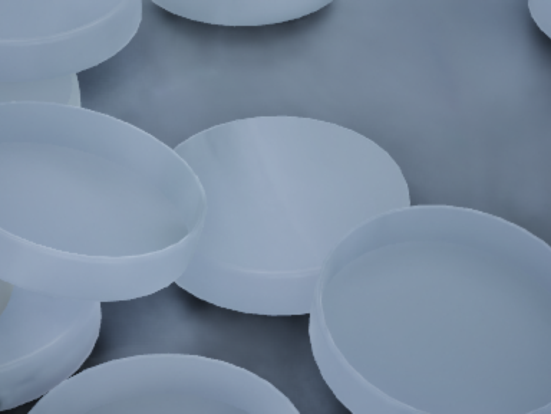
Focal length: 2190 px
Give me the range from the camera to the round lid near column 128, row 226. Round it. Answer: ~16 inches
the depth at the surface at column 383, row 85? Round it. Answer: ~19 inches
the surface at column 187, row 92 vs the surface at column 260, row 411, which is further away Answer: the surface at column 187, row 92
Estimate the distance that separates the round lid near column 128, row 226 and the surface at column 260, row 411. Round it. Answer: ~2 inches
Work out how far the surface at column 426, row 279 is from the camera's viewpoint. Round it. Answer: ~16 inches
In the actual world, the surface at column 33, row 161 is how far from the surface at column 383, row 85? Round it. Answer: ~4 inches
From the camera, how far is the surface at column 33, row 161? Round it. Answer: ~17 inches
